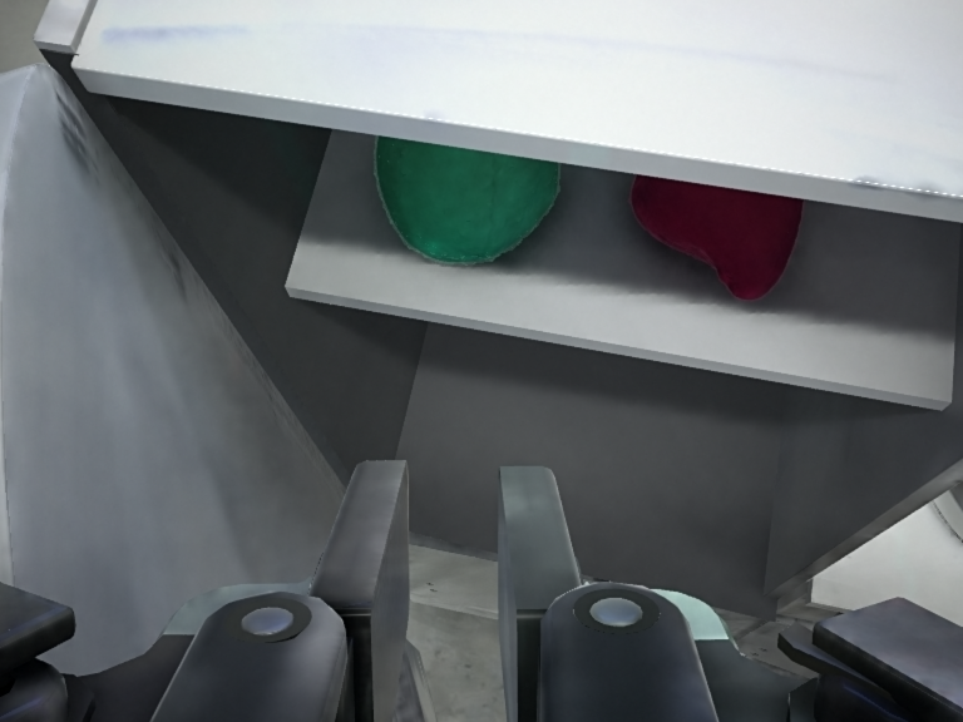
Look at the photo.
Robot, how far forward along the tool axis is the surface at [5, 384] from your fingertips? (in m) 0.018 m
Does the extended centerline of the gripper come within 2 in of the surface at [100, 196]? nope
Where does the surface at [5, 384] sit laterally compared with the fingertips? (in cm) left: 6.2 cm
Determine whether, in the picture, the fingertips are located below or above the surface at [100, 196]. below
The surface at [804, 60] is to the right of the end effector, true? yep
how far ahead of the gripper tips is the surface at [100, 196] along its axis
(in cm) 10.5 cm
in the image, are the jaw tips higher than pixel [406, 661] yep
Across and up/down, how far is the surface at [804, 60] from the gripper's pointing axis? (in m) right: 0.069 m; up: 0.058 m
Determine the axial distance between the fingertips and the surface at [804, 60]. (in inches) 4.0 in
